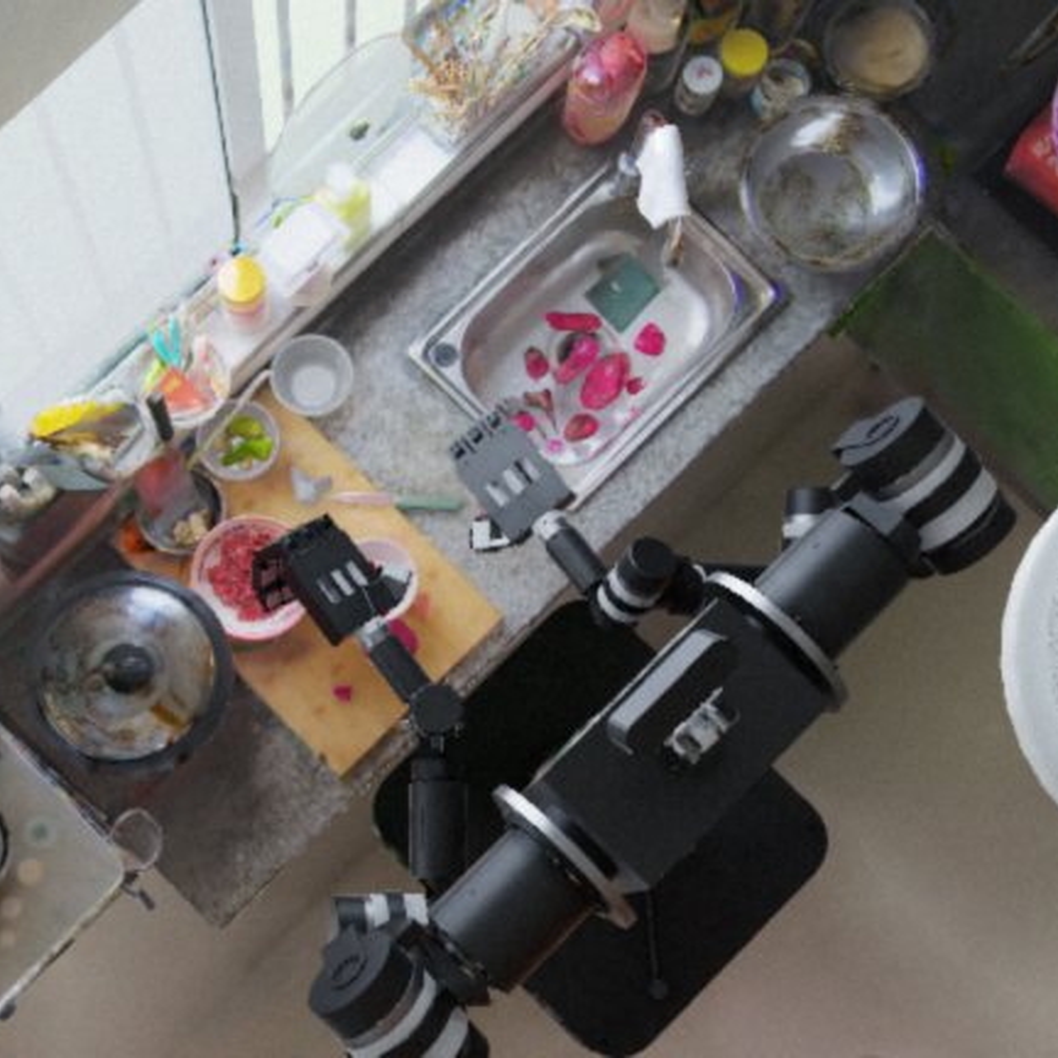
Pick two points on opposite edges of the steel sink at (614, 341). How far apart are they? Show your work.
Real span ≈ 35.1 cm
Opposite edges: (517, 244), (679, 406)
Span in pixels = √((679 − 517)² + (406 − 244)²) = 229 px
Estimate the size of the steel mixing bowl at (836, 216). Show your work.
Real span ≈ 28.4 cm
Opposite edges: (737, 181), (927, 181)
Span in pixels = 927 − 737 = 190 px
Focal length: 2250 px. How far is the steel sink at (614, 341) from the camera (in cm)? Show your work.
Distance = focal length × real span ÷ span in pixels = 2250 × 35.1 ÷ 229 = 344.9 cm
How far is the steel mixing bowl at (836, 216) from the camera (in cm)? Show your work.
Distance = focal length × real span ÷ span in pixels = 2250 × 28.4 ÷ 190 = 336.3 cm
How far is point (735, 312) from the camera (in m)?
3.42
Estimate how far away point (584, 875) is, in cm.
252.2
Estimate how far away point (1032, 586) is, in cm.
157.5
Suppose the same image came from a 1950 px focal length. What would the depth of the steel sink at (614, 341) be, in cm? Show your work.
Distance = focal length × real span ÷ span in pixels = 1950 × 35.1 ÷ 229 = 298.9 cm
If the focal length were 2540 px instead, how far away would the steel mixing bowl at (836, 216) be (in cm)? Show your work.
Distance = focal length × real span ÷ span in pixels = 2540 × 28.4 ÷ 190 = 379.7 cm
